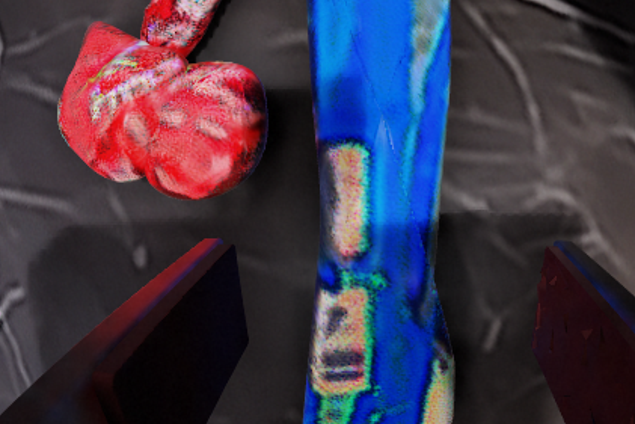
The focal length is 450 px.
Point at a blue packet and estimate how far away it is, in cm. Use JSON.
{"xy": [391, 14], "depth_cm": 9.6}
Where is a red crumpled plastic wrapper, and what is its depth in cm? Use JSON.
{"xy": [107, 103], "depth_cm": 9.4}
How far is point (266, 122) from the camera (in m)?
0.106
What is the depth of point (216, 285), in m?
0.070
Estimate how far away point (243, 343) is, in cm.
8.4
